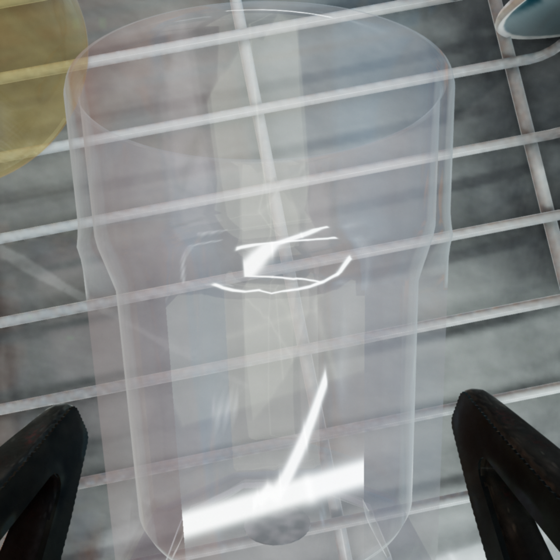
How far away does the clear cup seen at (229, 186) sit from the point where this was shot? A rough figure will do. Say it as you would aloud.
five centimetres
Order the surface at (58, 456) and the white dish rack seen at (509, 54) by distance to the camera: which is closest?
the surface at (58, 456)
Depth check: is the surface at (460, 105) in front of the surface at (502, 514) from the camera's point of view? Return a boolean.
false
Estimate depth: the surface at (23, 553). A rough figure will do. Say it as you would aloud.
eight centimetres
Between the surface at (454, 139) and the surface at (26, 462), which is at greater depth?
the surface at (454, 139)
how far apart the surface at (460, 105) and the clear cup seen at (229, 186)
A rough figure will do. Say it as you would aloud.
fourteen centimetres
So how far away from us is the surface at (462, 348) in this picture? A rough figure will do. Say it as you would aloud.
fifteen centimetres
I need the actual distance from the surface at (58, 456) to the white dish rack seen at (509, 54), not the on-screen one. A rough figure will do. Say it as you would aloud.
seventeen centimetres
